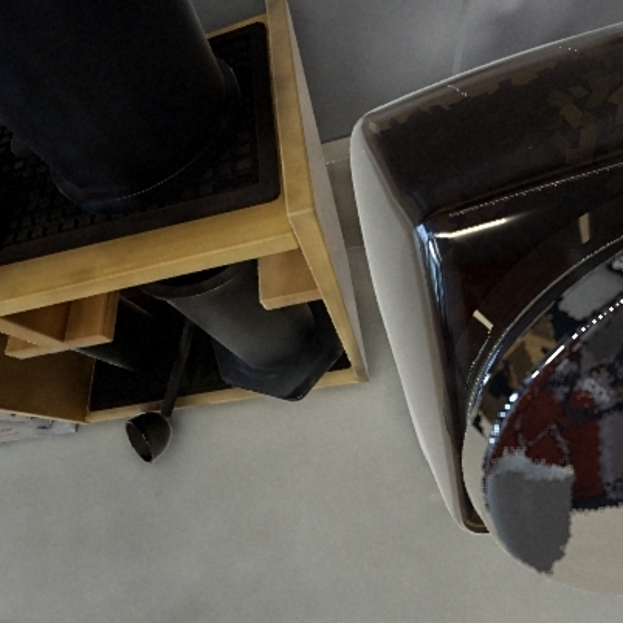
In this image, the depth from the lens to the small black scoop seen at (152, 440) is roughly 253 mm.
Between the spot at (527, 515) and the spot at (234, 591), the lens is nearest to the spot at (527, 515).
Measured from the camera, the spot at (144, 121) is 96 mm away.
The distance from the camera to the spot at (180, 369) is 271 mm.
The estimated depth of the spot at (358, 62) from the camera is 191 mm.
